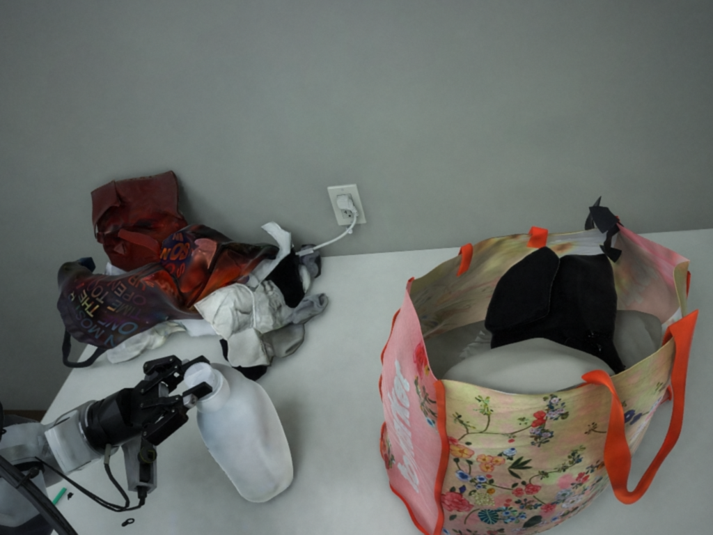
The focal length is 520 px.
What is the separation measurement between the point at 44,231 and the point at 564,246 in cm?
133.2

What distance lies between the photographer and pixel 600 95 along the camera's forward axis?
95.6 cm

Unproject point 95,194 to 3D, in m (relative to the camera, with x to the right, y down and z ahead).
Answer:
(-0.631, -0.176, 1.253)

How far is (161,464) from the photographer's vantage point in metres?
1.017

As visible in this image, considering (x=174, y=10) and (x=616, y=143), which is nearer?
(x=174, y=10)

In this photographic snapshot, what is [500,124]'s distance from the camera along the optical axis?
1.023 meters

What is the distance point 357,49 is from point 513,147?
1.208 ft

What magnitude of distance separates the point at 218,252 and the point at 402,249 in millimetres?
465

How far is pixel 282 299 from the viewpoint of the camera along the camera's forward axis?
1.209 metres

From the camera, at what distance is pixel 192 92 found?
1.065m

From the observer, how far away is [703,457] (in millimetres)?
809

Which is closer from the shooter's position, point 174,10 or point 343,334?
point 174,10

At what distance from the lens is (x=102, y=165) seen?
1.234m

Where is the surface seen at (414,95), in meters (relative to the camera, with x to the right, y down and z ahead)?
(0.113, -0.332, 1.005)

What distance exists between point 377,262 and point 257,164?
14.73 inches

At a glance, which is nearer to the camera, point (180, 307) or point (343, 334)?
point (180, 307)

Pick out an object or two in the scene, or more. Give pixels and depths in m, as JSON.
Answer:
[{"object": "off-white cloth", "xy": [250, 344], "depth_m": 1.091}, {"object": "crumpled garment", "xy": [277, 311], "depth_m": 1.168}, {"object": "dark red bag", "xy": [137, 304], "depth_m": 1.100}, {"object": "translucent white jug", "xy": [245, 421], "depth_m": 0.790}, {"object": "grey sock", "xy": [294, 333], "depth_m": 1.159}]

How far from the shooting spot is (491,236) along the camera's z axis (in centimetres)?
122.9
